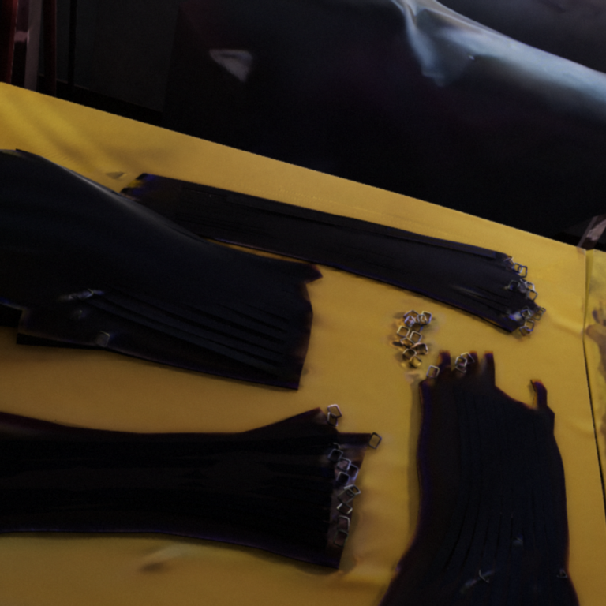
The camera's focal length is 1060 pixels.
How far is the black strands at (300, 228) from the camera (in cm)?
217.8
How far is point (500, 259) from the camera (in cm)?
230.7
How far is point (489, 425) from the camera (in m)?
1.979
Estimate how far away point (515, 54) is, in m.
2.955
